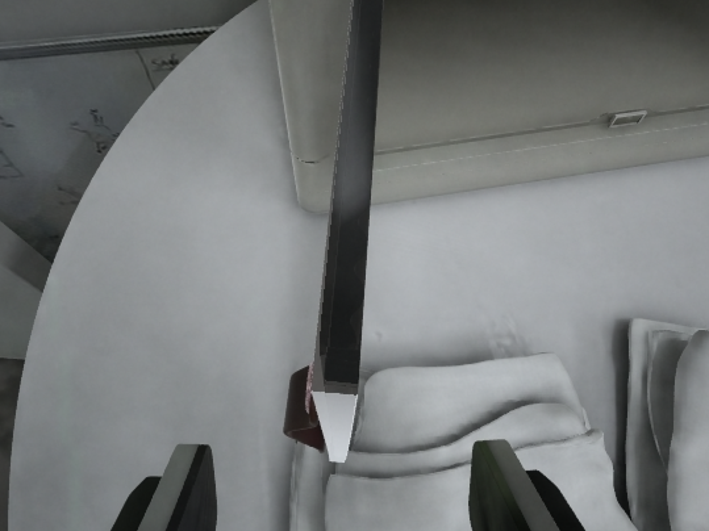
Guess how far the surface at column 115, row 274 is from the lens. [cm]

~36.4 centimeters

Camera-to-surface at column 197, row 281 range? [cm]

~36.3 centimeters

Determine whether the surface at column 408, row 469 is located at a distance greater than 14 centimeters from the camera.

Yes

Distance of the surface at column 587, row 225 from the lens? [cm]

~38.9 centimeters

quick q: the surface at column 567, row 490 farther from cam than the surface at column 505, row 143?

No

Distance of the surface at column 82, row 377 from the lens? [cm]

~33.4 centimeters

